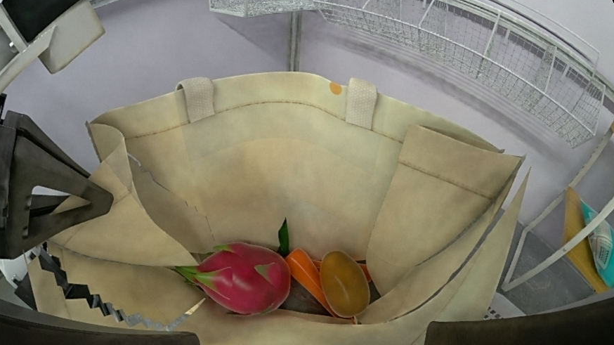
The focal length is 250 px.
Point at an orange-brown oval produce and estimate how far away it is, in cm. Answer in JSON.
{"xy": [347, 293], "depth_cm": 27.5}
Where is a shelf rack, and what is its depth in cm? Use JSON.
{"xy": [574, 218], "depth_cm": 24.1}
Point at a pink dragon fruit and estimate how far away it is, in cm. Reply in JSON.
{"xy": [265, 277], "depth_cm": 27.4}
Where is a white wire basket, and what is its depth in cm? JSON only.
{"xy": [485, 57], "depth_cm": 26.0}
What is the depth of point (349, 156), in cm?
21.7
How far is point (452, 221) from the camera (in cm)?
15.5
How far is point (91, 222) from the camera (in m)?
0.132
